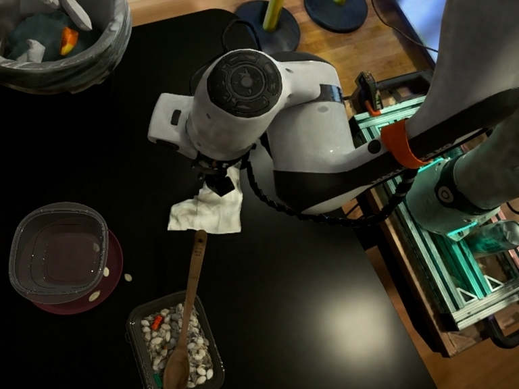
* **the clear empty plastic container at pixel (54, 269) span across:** 160 mm
